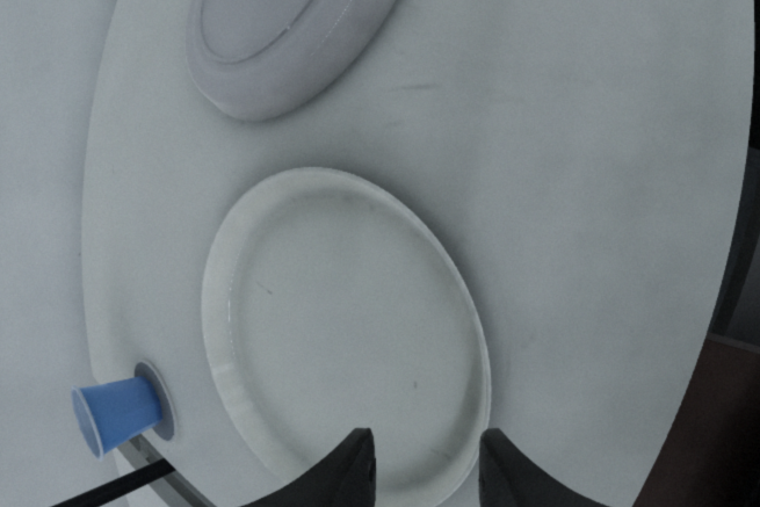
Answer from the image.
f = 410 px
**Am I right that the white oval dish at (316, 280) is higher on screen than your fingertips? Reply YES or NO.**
YES

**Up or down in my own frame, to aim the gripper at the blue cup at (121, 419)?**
down

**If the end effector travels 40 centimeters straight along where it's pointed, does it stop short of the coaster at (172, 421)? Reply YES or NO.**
NO

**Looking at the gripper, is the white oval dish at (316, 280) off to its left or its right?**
left

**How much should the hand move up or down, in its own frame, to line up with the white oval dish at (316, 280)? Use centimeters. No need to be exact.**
up 4 centimeters

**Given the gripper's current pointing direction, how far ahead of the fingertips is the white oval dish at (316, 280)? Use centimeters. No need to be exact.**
about 10 centimeters

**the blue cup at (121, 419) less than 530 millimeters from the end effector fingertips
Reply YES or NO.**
YES

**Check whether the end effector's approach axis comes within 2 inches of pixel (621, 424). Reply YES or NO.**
NO

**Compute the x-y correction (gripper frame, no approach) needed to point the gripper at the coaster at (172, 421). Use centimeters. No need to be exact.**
left 24 centimeters; down 11 centimeters

